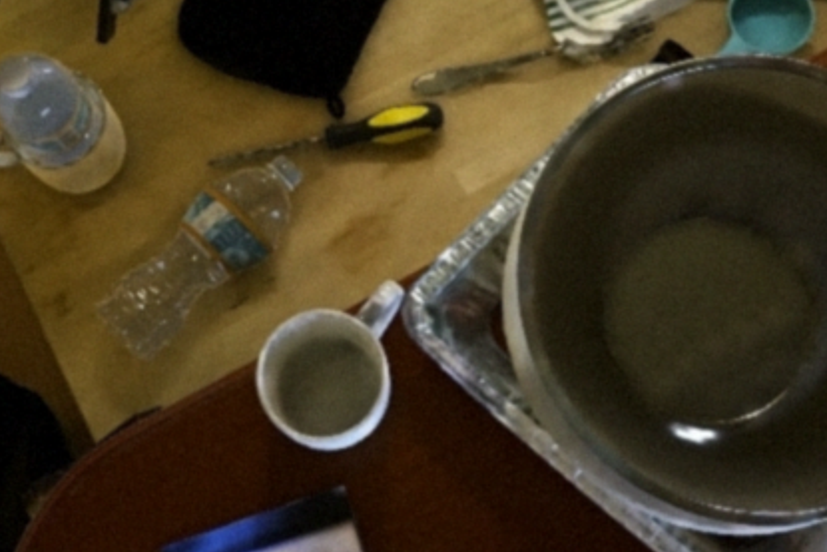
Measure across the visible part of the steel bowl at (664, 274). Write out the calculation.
Actual span ≈ 25.8 cm
Edge pixels: (756, 54), (756, 525)
Span in pixels = 525 - 54 = 471 px
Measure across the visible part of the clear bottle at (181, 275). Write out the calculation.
Actual span ≈ 19.3 cm
Edge pixels: (119, 338), (292, 165)
Span in pixels = sqrt((292 - 119)^2 + (338 - 165)^2) = 245 px
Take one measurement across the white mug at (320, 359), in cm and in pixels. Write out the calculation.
Actual span ≈ 8.1 cm
Edge pixels: (261, 352), (388, 369)
Span in pixels = sqrt((388 - 261)^2 + (369 - 352)^2) = 128 px
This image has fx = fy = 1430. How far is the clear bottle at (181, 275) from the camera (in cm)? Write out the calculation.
Depth = focal length * actual span / span in pixels = 1430 * 19.3 / 245 = 112.6 cm
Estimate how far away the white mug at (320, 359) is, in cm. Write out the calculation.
Depth = focal length * actual span / span in pixels = 1430 * 8.1 / 128 = 90.5 cm
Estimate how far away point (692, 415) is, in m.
0.887
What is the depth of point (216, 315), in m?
1.169
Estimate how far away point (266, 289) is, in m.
1.174
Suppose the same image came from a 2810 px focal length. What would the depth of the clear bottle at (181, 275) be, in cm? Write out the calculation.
Depth = focal length * actual span / span in pixels = 2810 * 19.3 / 245 = 221.4 cm
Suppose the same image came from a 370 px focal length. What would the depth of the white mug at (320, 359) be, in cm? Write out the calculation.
Depth = focal length * actual span / span in pixels = 370 * 8.1 / 128 = 23.4 cm
